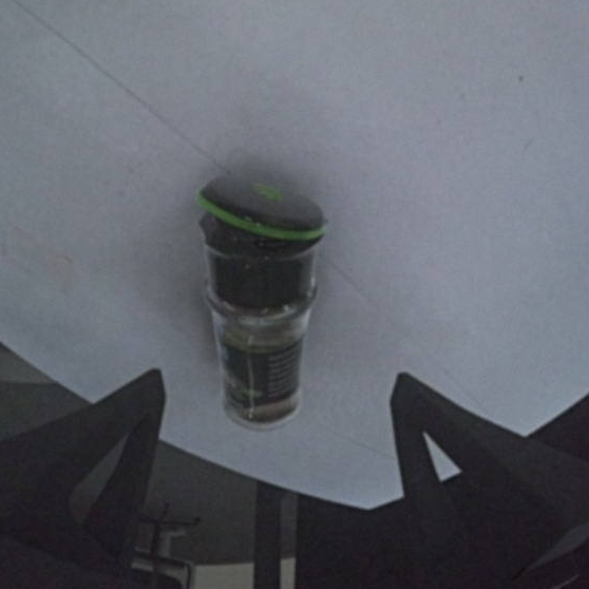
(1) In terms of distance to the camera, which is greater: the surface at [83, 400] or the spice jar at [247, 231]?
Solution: the surface at [83, 400]
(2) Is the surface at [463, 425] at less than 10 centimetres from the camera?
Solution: yes
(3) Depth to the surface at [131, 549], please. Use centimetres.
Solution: roughly 7.6 centimetres
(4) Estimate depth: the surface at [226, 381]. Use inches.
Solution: roughly 5.7 inches
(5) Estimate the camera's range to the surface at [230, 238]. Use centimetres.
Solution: roughly 10.0 centimetres
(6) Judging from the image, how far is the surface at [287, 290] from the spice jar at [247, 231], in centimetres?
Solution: roughly 2.2 centimetres
